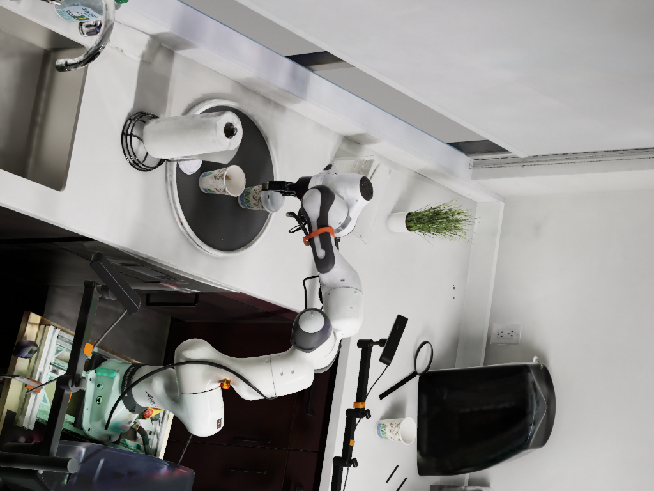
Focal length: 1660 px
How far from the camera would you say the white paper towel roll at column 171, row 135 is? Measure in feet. 14.6 ft
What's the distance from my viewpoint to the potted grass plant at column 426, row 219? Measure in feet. 17.5 ft
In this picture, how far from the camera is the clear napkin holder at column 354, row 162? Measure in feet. 16.9 ft
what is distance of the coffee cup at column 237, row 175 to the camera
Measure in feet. 15.5 ft
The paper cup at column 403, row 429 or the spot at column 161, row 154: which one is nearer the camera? The spot at column 161, row 154
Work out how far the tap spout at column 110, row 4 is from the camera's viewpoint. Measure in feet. 13.1 ft
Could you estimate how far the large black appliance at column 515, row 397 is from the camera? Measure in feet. 17.4 ft
